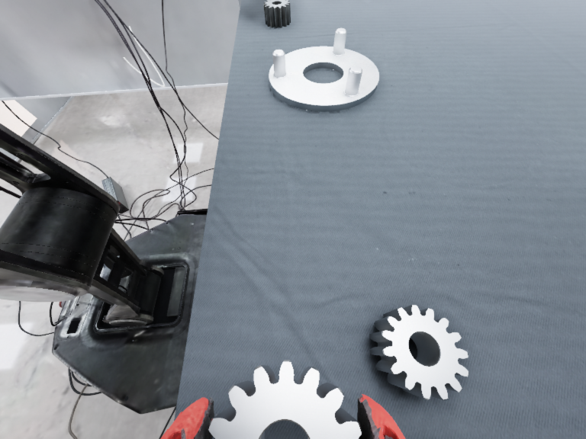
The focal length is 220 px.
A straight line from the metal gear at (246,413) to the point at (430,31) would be 50.0cm long.
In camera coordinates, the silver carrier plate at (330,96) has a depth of 25.5cm.
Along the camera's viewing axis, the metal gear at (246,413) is 6.1cm out.
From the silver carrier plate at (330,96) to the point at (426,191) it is 15.1cm.
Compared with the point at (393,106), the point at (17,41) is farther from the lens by 71.5cm.
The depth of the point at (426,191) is 19.5cm.
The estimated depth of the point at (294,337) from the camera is 14.1cm.
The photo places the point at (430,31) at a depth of 34.6cm.
